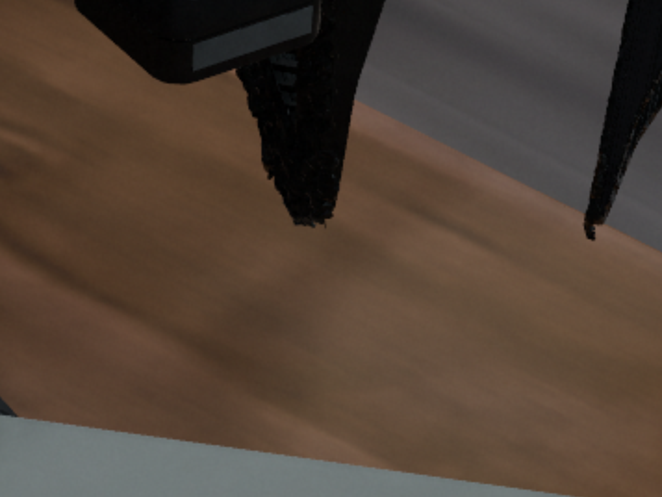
Not the pixel distance, the real one: how far is the surface at (214,245) from the surface at (421,369)? A rough figure will do.
roughly 9 cm
I'd like the distance from the camera to the surface at (154,379). A rough figure will do.
roughly 163 cm
Quick one: the surface at (473,191) or the surface at (288,121), which is farther out from the camera?
the surface at (473,191)
What distance is the surface at (130,345) from the camera at? A rough figure will do.
roughly 164 cm
How far away does the surface at (214,245) sit from the point where this was shot? A rough figure will do.
roughly 169 cm
How far is the surface at (403,136) from me, looking through this camera? A rough figure will do.
roughly 175 cm
